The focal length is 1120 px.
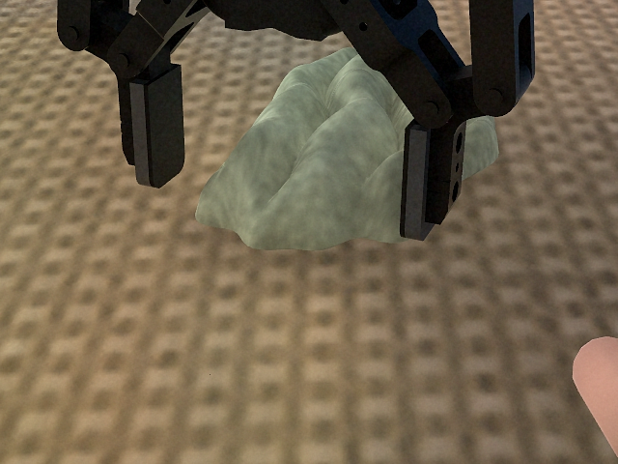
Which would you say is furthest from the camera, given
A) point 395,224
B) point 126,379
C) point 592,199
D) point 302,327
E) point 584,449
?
point 592,199

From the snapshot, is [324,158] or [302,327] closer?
[302,327]

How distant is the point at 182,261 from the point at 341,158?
0.199ft

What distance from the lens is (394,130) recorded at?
1.275 feet

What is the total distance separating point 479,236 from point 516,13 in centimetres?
9.2

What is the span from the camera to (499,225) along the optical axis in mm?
377

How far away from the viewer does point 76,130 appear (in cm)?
45.4

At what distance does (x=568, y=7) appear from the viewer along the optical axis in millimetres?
597

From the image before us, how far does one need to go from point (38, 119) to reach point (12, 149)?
3.0 cm

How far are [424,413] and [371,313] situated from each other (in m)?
0.05

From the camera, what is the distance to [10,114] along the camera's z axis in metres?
0.47

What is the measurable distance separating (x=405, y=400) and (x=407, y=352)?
2.3cm

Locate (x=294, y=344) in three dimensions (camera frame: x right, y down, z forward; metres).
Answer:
(-0.004, 0.032, 0.317)

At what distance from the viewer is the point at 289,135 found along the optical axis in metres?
0.38

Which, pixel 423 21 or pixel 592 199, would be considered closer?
pixel 423 21

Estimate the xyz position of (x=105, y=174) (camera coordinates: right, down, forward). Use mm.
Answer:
(-76, -21, 419)

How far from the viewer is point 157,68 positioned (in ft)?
1.19

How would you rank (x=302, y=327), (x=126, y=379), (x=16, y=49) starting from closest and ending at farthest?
1. (x=126, y=379)
2. (x=302, y=327)
3. (x=16, y=49)

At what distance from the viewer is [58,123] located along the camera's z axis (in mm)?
461

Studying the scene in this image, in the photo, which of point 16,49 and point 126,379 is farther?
point 16,49

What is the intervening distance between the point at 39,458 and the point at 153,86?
0.435 ft

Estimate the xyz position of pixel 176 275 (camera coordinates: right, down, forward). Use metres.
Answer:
(-0.042, 0.014, 0.354)

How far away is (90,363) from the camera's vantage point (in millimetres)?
311
